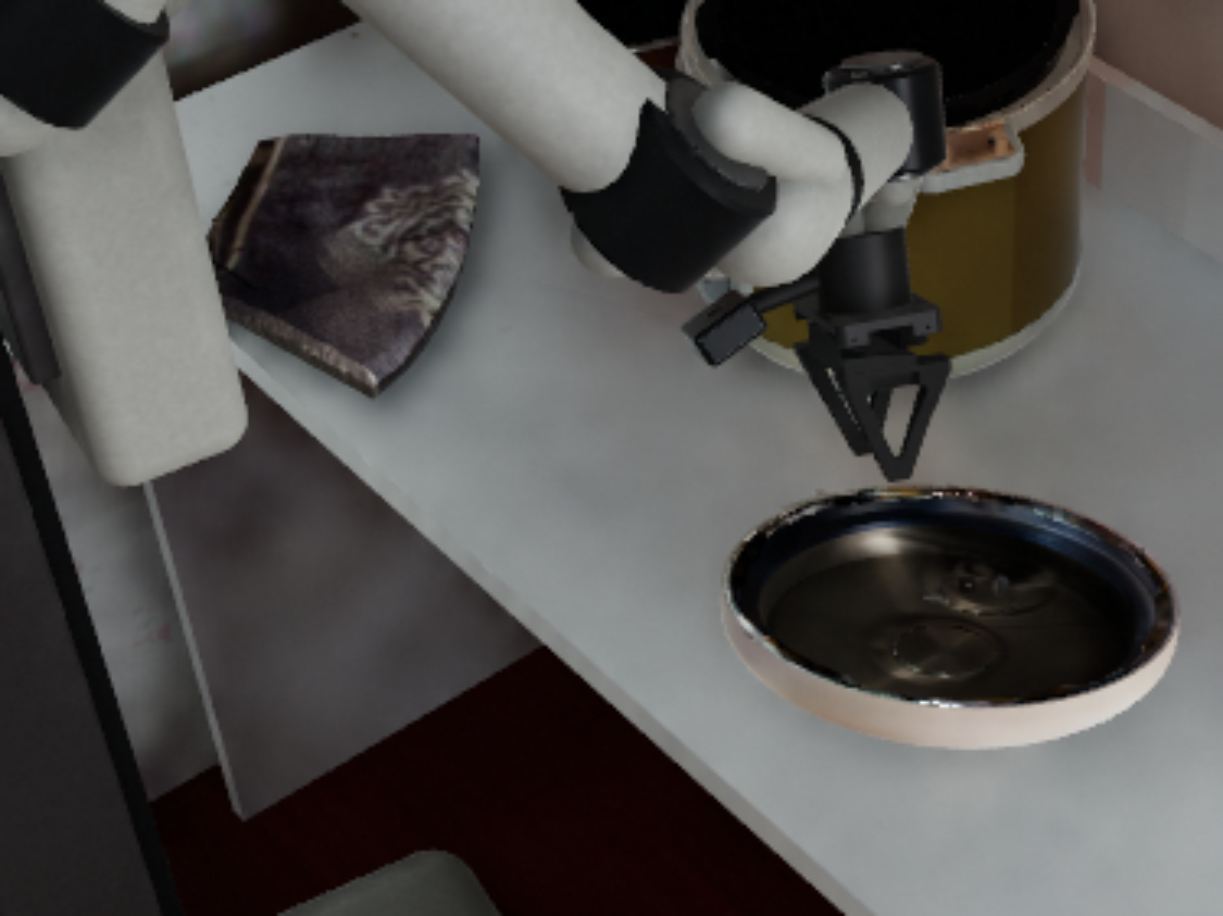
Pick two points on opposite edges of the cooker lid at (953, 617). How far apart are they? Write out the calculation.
Physical span ≈ 26.0 cm
Edges: (720, 617), (1180, 617)
Span in pixels = 1180 − 720 = 460 px
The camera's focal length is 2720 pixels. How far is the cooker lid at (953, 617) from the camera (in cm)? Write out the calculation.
Depth = focal length × physical span / span in pixels = 2720 × 26.0 / 460 = 153.7 cm
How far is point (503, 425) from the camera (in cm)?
182.7
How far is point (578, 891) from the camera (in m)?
2.512
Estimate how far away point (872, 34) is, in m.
1.894
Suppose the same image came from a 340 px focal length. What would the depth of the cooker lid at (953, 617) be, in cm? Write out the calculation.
Depth = focal length × physical span / span in pixels = 340 × 26.0 / 460 = 19.2 cm
